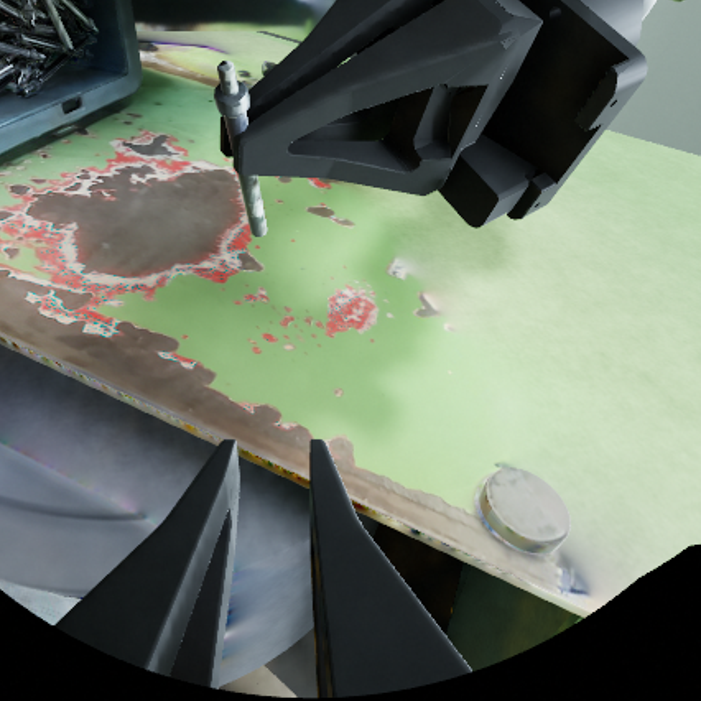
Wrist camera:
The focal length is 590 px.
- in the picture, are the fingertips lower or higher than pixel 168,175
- In the picture, the fingertips appear lower than pixel 168,175.
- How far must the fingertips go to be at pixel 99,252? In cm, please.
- Roughly 24cm.
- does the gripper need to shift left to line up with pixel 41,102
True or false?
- True.
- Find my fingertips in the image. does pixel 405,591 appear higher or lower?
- In the image, pixel 405,591 appears lower than the fingertips.
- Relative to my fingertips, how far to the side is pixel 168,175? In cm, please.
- Probably 9cm left.
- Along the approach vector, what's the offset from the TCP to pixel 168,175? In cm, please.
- 31cm from the fingertips.
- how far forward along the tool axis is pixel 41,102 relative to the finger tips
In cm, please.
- 33cm more.
